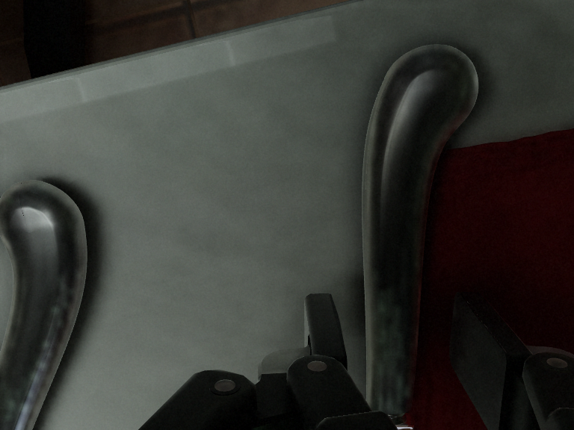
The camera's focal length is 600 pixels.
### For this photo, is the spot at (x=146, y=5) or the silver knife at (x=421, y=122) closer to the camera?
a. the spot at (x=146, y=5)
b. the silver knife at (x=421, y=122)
b.

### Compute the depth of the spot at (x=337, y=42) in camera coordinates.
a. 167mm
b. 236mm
a.

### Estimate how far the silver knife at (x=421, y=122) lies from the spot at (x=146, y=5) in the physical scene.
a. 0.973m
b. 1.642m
a.

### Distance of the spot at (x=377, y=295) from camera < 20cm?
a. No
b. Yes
b.

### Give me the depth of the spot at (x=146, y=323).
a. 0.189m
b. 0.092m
a.

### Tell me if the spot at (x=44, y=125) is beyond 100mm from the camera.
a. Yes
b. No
a.

